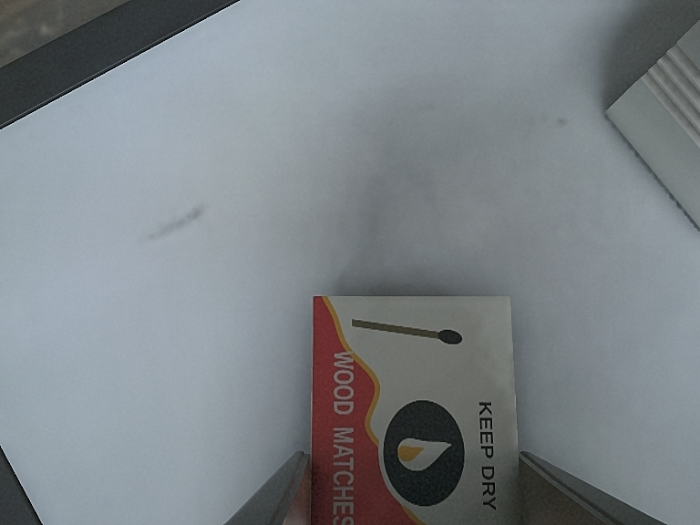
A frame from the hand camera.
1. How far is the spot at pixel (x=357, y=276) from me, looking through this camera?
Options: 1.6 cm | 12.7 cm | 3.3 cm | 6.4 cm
12.7 cm
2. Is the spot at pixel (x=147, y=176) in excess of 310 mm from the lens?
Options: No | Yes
No
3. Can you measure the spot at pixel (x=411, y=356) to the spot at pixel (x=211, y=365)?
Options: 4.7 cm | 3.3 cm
4.7 cm
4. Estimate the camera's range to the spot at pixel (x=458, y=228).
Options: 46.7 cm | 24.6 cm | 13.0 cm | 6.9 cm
13.0 cm
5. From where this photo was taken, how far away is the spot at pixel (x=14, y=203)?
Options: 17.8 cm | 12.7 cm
12.7 cm
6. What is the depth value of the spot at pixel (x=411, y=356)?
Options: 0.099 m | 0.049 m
0.099 m
